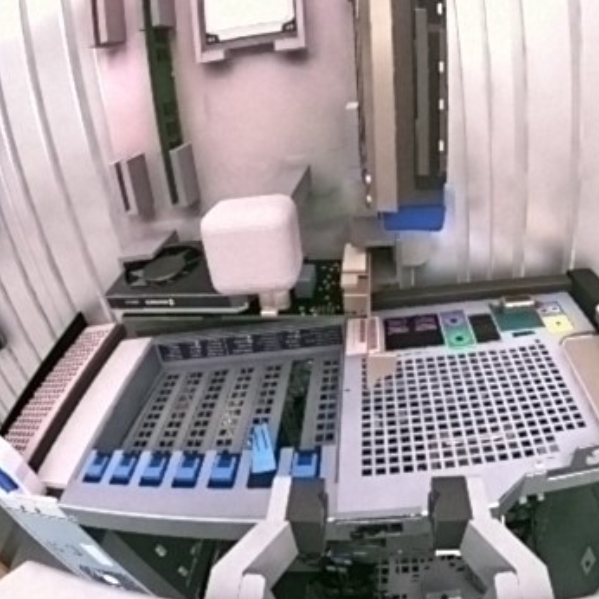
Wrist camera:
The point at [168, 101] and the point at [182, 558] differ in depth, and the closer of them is the point at [168, 101].
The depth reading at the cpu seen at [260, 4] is 19.5 cm.
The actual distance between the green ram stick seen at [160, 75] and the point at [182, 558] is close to 33.8 cm.
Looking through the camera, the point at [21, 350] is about 37.5 cm away.
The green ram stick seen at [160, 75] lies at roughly 21.3 cm from the camera.
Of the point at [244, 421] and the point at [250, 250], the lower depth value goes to the point at [250, 250].
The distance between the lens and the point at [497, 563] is 8.3 cm.
